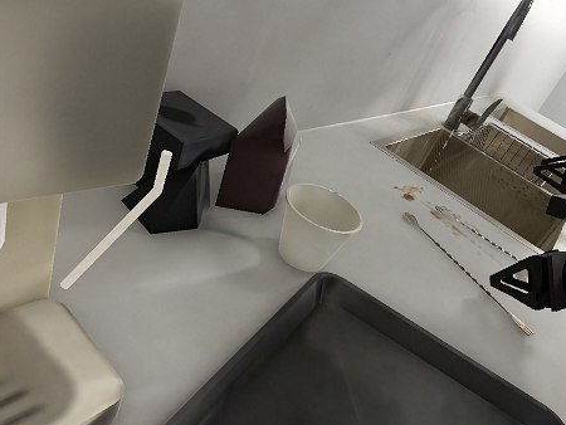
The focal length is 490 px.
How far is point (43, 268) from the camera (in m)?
0.34
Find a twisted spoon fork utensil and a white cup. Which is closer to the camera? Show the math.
Twisted spoon fork utensil: pixel (528, 332), depth ~ 65.1 cm
White cup: pixel (312, 230), depth ~ 52.1 cm
Depths: 52.1 < 65.1
Closer: white cup
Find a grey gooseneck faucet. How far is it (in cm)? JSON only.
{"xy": [517, 22], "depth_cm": 104.0}
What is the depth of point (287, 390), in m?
0.42
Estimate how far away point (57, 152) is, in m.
0.21
